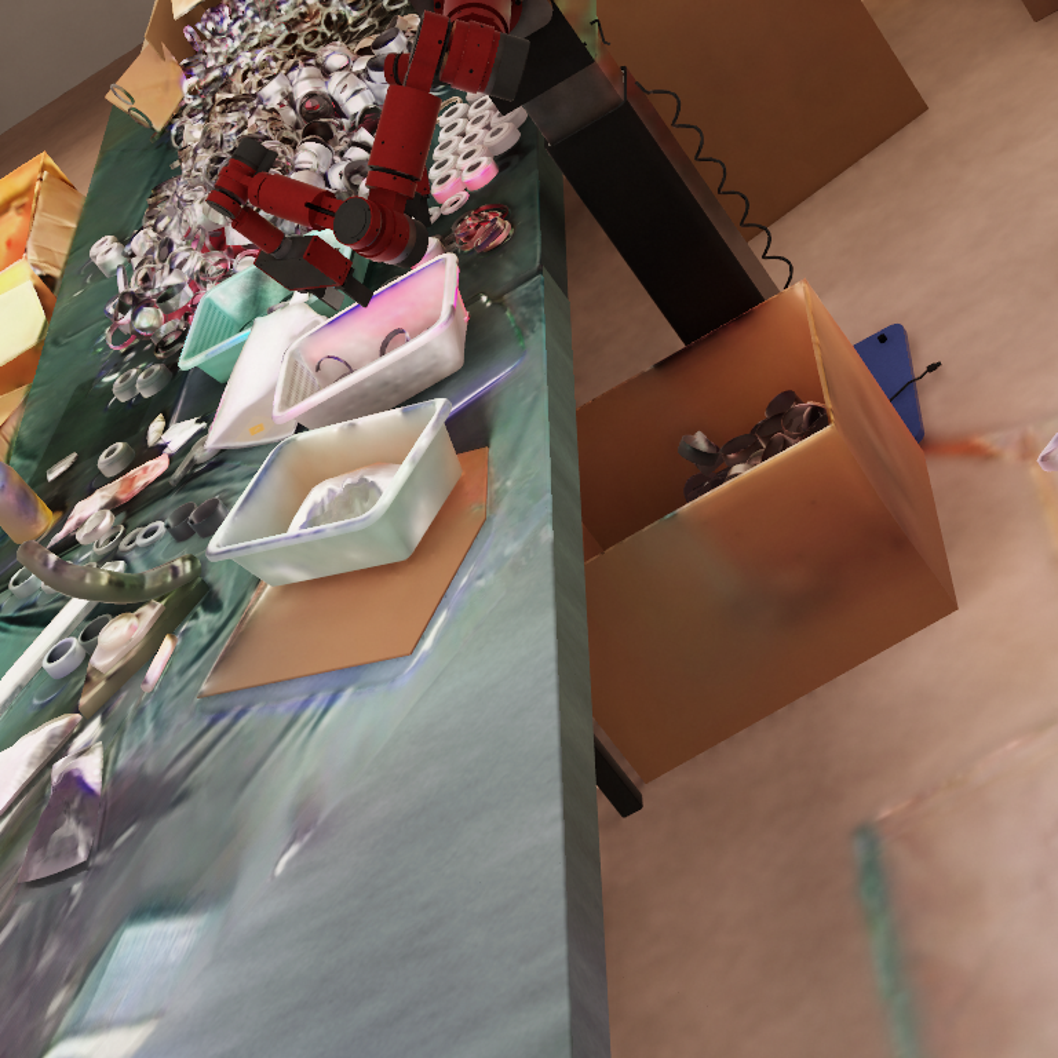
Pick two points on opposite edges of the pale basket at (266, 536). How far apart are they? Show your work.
Real span ≈ 39.6 cm
Edge pixels: (217, 530), (461, 469)
Span in pixels = √((461 - 217)² + (530 - 469)²) = 252 px
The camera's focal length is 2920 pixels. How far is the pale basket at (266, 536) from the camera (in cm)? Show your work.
Depth = focal length · real span / span in pixels = 2920 · 39.6 / 252 = 458.9 cm
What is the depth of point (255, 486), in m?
4.518
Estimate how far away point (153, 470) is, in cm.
512.8
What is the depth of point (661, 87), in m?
5.942
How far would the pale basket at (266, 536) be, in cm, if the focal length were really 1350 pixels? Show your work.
Depth = focal length · real span / span in pixels = 1350 · 39.6 / 252 = 212.1 cm
